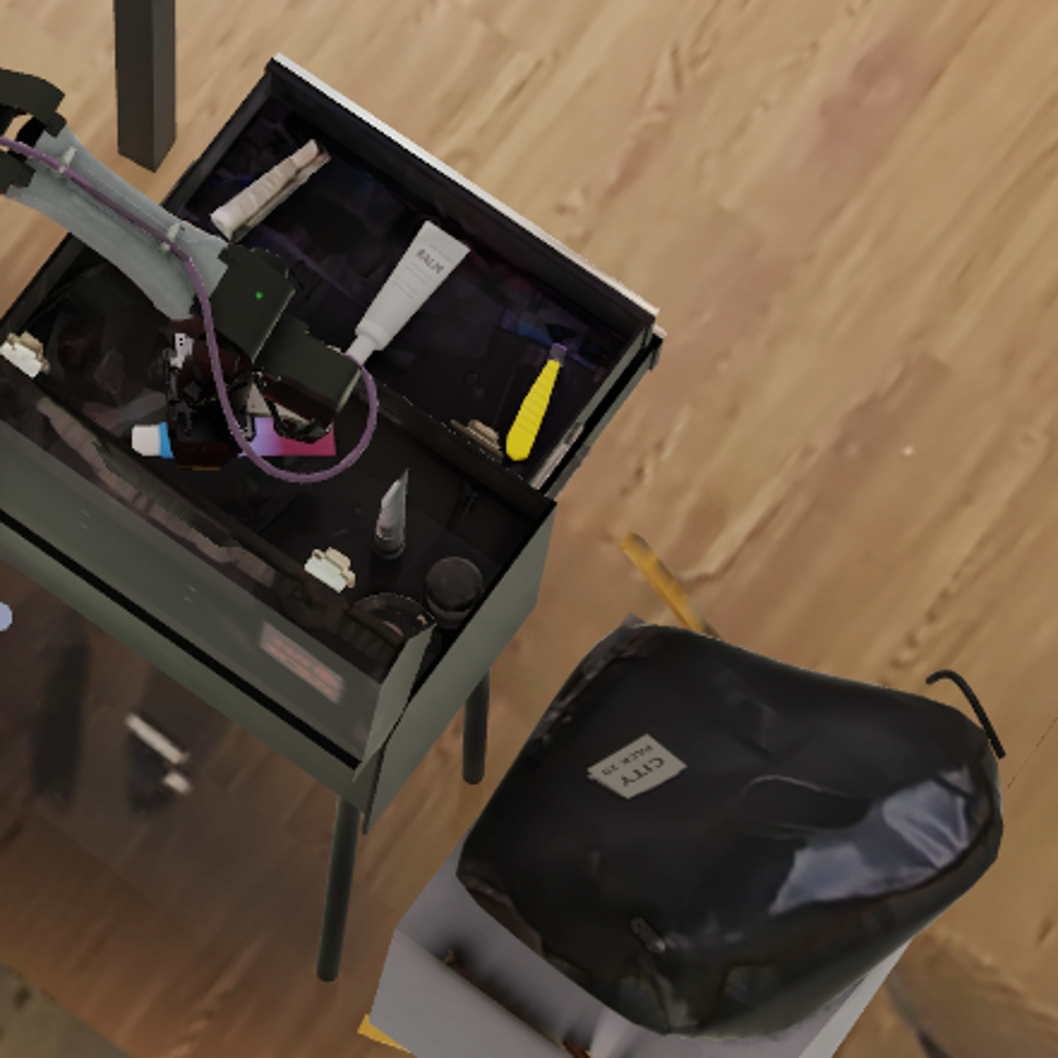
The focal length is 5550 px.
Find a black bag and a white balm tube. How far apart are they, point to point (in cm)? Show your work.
Black bag: at (624, 862), depth ≈ 464.9 cm
White balm tube: at (411, 281), depth ≈ 458.9 cm
Offset in the image plane ≈ 51.7 cm
Depth offset = 464.9 - 458.9 = 6.0 cm
Straight-line distance = sqrt(offset in the image plane^2 + depth offset^2) = sqrt(51.7^2 + 6.0^2) = 52.0 cm
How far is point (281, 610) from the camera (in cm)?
419.1
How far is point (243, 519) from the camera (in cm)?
447.1
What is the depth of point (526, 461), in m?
4.56
